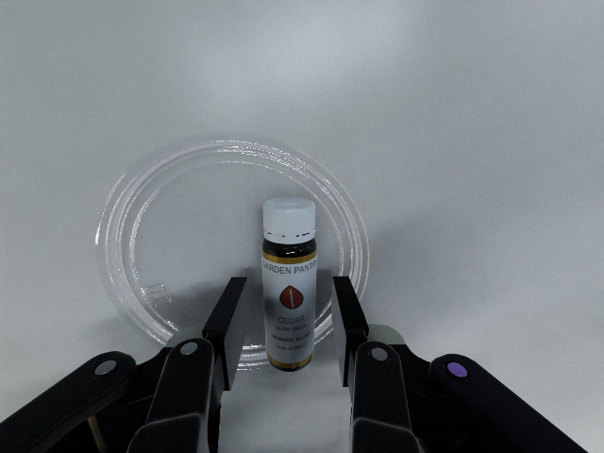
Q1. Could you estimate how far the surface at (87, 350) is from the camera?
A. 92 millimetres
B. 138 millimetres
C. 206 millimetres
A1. B.

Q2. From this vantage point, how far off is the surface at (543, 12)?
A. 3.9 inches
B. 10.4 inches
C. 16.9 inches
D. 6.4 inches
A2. A.

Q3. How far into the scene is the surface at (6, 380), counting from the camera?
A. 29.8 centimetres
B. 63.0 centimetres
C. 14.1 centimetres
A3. C.

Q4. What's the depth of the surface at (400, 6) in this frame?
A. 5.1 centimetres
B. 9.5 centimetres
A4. B.

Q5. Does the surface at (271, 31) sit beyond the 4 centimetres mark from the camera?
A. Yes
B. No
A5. A.

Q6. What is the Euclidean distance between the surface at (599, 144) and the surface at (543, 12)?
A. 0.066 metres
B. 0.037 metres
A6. A.

